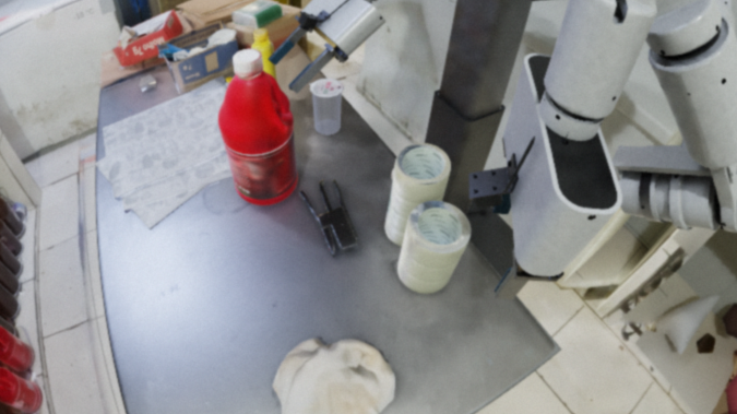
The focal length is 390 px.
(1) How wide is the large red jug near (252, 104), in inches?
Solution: ~4.9 inches
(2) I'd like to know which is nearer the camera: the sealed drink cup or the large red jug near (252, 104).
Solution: the large red jug
